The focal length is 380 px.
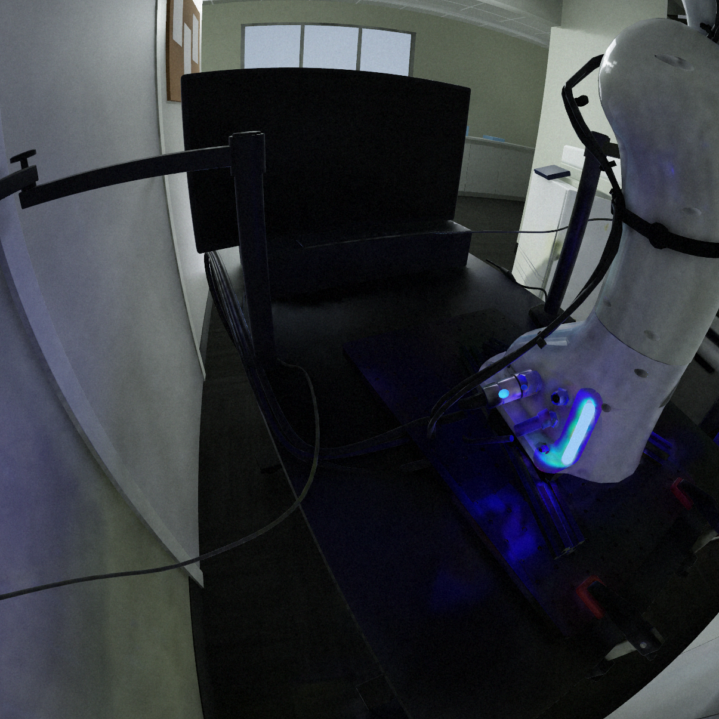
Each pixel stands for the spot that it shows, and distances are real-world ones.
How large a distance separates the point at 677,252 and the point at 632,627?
302mm

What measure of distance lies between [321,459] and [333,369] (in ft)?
0.503

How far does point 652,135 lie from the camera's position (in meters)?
0.140

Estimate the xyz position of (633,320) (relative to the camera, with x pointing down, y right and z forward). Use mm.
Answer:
(-32, 216, 242)

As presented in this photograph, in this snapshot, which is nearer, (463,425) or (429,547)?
(429,547)

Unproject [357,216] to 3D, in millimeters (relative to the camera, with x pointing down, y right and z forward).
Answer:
(-278, -5, 698)

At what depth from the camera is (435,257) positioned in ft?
2.529

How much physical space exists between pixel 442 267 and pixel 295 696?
113.0 centimetres

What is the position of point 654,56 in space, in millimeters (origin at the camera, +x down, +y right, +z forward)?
(-166, 158, 111)

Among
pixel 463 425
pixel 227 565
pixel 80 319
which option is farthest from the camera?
pixel 227 565

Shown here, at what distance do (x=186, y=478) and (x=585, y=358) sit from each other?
1147 millimetres

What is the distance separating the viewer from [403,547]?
1.030ft

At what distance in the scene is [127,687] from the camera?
1.142 ft

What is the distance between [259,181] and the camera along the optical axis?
368 mm

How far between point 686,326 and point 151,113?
4.486 feet

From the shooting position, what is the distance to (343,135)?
1.929 feet

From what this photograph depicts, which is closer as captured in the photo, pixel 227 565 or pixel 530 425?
pixel 530 425

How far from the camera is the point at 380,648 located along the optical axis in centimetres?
23.8

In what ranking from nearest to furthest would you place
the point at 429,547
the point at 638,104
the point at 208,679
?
the point at 638,104 < the point at 429,547 < the point at 208,679

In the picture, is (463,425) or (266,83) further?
(266,83)

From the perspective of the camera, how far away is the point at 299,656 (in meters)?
0.786

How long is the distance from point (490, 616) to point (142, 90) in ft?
4.425

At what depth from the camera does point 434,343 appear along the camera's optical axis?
54.8cm
